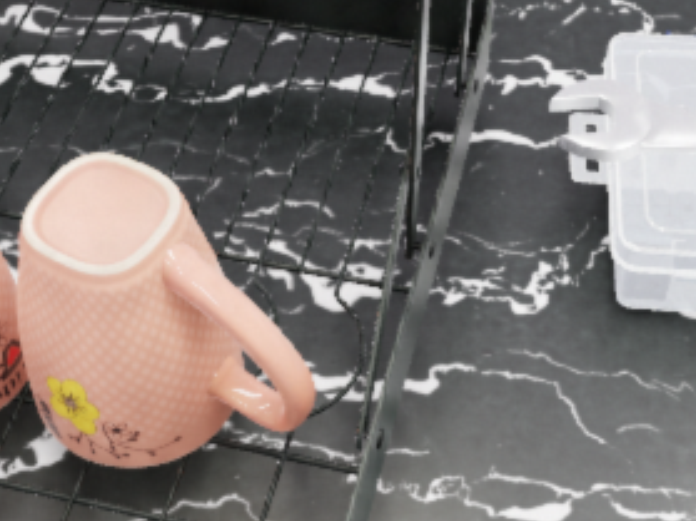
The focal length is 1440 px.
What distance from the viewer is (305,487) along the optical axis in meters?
0.562

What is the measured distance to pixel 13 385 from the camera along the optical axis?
55.0cm

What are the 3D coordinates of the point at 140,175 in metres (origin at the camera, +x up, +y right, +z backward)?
(0.029, -0.071, -0.489)

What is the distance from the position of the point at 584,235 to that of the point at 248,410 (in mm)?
199

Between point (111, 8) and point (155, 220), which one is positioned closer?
point (155, 220)

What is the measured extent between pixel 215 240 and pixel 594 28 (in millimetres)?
234

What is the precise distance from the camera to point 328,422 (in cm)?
58.1

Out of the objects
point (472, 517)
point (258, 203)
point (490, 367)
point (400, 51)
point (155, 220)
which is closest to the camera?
point (155, 220)

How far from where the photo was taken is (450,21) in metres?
0.678

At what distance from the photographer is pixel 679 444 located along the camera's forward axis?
1.890 feet

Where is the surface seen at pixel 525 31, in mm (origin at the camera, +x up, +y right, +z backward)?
(117, 90, -734)

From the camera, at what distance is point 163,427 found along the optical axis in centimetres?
51.7

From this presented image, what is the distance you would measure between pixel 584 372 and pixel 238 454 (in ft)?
0.479

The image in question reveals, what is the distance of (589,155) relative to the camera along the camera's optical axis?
24.05 inches

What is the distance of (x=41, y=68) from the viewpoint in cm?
71.6

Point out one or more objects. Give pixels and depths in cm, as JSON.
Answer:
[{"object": "clear plastic container", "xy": [684, 240], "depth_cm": 58.4}]

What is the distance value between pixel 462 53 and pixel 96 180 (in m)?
0.186

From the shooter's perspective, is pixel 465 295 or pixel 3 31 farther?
pixel 3 31
